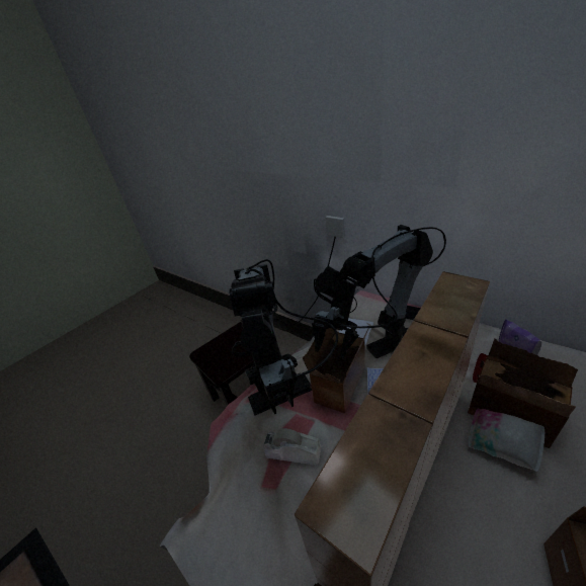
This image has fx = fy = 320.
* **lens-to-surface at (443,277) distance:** 0.762 m
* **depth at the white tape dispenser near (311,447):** 0.885 m
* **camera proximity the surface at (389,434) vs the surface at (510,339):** the surface at (389,434)
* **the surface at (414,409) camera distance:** 0.489 m
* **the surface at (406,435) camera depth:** 0.455 m
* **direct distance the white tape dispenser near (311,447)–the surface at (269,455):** 0.118 m
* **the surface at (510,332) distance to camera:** 1.029 m
